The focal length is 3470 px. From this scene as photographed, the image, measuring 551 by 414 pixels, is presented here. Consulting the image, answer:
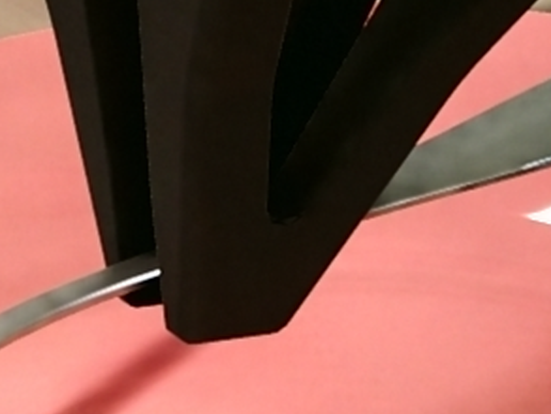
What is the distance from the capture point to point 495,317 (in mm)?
444

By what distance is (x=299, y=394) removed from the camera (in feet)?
1.42

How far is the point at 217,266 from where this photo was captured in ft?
1.14

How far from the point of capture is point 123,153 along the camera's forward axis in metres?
0.35

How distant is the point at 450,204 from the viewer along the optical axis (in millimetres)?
460

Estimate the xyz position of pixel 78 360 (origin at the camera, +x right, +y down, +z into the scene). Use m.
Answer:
(-0.025, 0.019, 0.440)

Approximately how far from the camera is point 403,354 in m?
0.44

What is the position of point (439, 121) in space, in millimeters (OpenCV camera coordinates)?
(22, -11, 465)

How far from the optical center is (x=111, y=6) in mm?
340

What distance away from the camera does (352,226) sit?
356 millimetres

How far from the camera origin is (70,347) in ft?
1.45

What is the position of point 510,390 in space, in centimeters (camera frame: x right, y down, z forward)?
(2.9, 2.3, 43.1)
